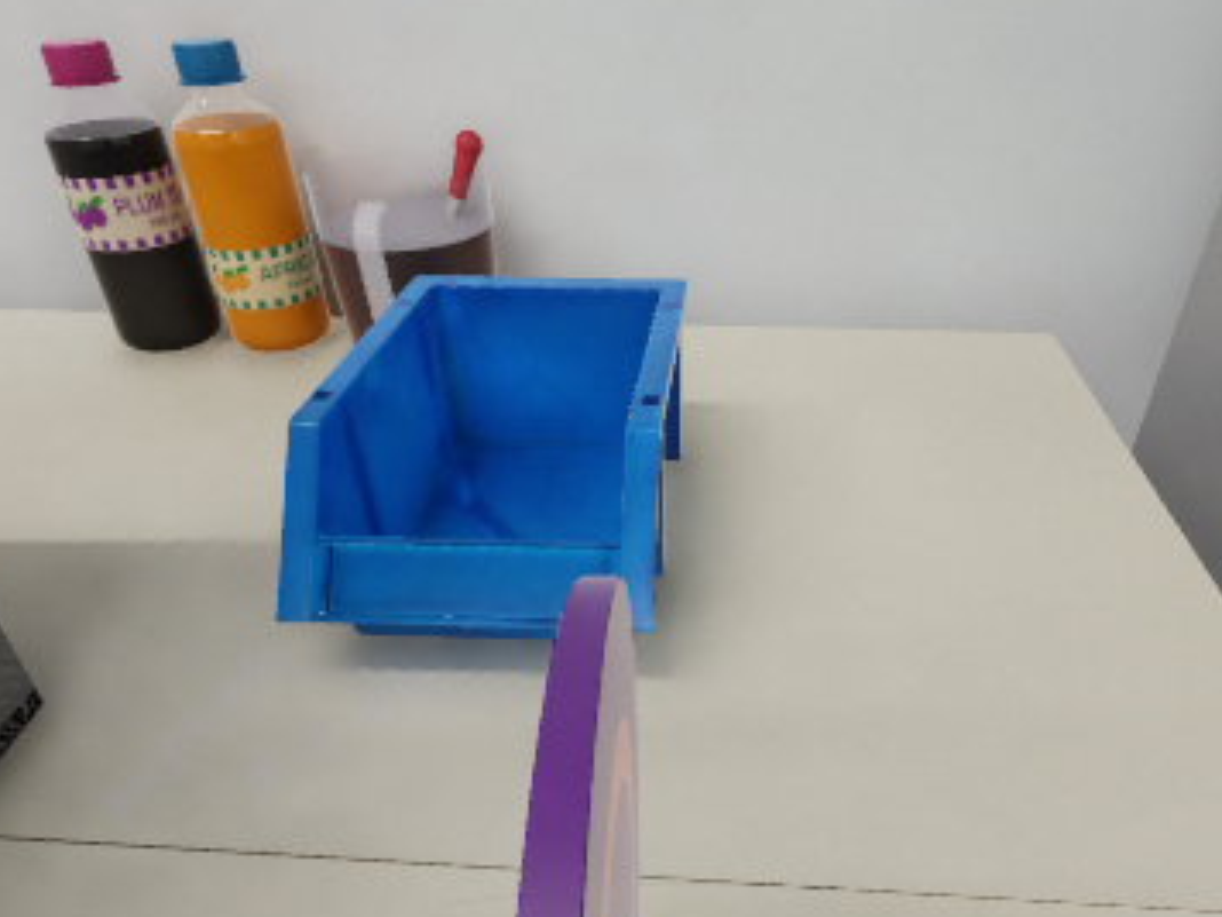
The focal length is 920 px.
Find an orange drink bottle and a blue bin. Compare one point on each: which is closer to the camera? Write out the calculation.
Orange drink bottle: pixel (259, 183), depth: about 48.5 cm
Blue bin: pixel (468, 406), depth: about 43.1 cm
Depths: 43.1 < 48.5
Answer: blue bin
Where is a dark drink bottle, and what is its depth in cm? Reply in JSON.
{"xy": [111, 183], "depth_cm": 48.0}
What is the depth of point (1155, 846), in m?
0.257
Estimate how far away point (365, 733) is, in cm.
29.4
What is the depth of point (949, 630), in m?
0.332
